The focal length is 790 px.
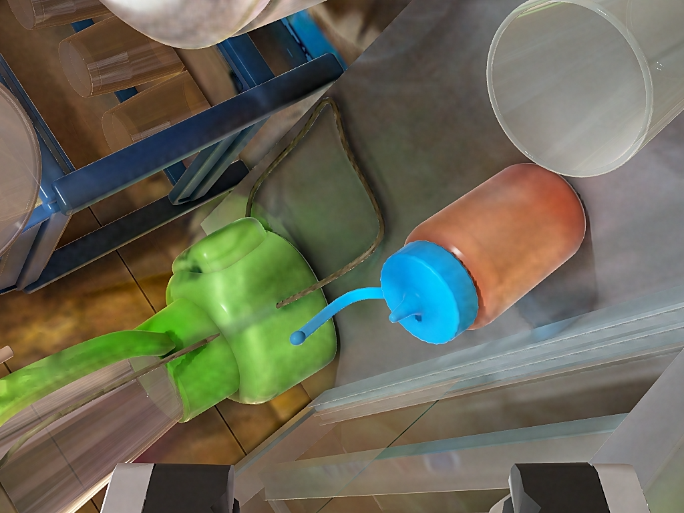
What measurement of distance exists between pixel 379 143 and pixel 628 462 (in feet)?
1.13

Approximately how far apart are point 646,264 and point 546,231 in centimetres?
6.8

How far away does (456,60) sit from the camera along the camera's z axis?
1.684 feet

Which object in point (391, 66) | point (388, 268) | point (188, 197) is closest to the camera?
point (388, 268)

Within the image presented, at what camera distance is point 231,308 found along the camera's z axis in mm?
714

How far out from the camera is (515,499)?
0.10 meters

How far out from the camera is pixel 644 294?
49.1 cm

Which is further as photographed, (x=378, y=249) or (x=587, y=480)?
(x=378, y=249)

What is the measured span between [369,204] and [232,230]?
6.36 inches

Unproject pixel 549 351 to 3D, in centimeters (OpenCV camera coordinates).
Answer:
(14.0, 6.4, 53.4)

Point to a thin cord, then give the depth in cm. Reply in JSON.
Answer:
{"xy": [315, 111], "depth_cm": 63.7}

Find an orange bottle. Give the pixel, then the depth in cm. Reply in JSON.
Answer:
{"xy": [534, 213], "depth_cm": 46.7}

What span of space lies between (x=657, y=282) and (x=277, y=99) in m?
0.35

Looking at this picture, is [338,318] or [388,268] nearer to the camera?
[388,268]

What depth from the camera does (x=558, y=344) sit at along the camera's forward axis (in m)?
0.52

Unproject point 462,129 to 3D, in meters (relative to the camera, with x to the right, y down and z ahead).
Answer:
(0.082, -0.087, 0.537)

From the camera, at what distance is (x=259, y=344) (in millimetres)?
722

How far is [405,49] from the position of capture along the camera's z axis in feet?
1.78

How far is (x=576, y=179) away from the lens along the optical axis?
1.600 ft
